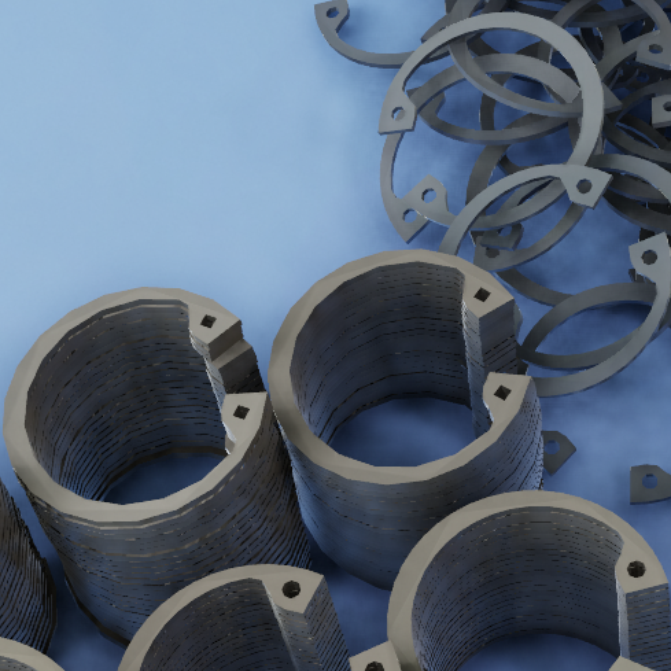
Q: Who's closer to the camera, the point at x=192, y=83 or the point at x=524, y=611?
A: The point at x=524, y=611.
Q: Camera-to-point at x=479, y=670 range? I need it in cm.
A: Roughly 31.8 cm.
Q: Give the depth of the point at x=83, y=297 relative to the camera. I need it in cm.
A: Roughly 34.9 cm.
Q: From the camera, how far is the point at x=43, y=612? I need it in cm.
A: Roughly 31.3 cm.
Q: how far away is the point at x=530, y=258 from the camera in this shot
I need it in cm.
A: Roughly 34.4 cm.
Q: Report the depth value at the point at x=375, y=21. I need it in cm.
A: Roughly 38.4 cm.
